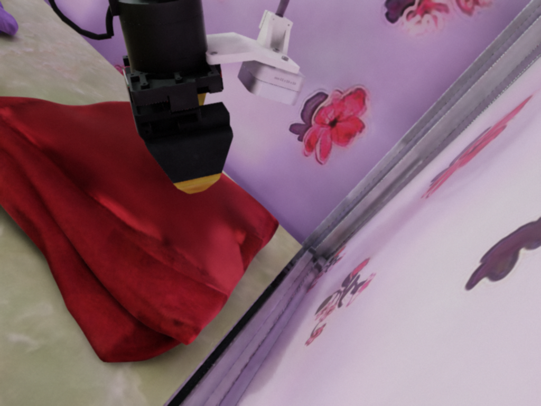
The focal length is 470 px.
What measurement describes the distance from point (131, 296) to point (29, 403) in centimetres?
8.4

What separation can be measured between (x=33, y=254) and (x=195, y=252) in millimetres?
110

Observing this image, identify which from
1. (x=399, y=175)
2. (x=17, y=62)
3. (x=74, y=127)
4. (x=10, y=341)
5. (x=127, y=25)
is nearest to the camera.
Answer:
(x=10, y=341)

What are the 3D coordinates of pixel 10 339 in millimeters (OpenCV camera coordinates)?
(-143, 75, 260)

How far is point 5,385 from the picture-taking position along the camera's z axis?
0.24m

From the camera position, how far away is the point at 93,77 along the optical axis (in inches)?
23.37

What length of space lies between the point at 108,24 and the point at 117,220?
0.13 metres

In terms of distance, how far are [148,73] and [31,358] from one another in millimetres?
191

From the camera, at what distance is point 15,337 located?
0.26m

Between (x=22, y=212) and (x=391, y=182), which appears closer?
(x=22, y=212)

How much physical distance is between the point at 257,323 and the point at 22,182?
23.3 centimetres

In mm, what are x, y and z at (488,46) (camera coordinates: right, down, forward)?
(259, -186, 562)

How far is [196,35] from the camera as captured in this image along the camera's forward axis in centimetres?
32.0

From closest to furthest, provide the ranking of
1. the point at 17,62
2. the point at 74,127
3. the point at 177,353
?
1. the point at 177,353
2. the point at 74,127
3. the point at 17,62

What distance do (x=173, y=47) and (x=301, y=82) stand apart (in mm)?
99

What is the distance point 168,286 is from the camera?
1.056 feet

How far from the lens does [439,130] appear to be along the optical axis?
0.59 m

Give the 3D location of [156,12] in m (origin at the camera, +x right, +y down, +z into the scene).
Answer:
(-0.072, -0.120, 0.298)

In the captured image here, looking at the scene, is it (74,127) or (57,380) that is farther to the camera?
(74,127)

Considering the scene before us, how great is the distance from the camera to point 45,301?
294mm

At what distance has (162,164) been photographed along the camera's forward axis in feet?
1.07

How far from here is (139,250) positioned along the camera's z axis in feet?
1.07
